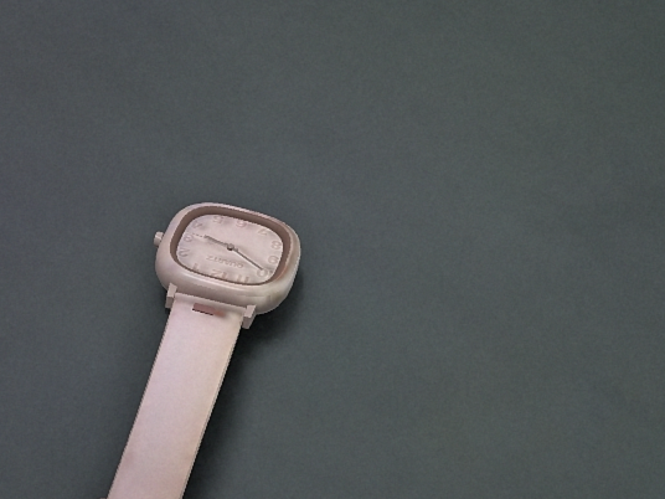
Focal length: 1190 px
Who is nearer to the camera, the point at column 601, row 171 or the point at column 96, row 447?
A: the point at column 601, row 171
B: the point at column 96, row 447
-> B
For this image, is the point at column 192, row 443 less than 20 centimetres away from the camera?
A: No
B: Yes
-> A
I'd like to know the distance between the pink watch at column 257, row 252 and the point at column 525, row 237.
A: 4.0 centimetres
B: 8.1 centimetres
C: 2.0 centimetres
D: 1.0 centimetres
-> B
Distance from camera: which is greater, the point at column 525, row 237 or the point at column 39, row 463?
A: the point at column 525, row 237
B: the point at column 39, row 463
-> A
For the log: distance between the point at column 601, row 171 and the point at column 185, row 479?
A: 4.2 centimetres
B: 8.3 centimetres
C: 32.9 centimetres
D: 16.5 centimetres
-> D
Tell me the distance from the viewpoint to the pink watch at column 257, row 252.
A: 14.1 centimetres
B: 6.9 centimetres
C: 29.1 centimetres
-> C
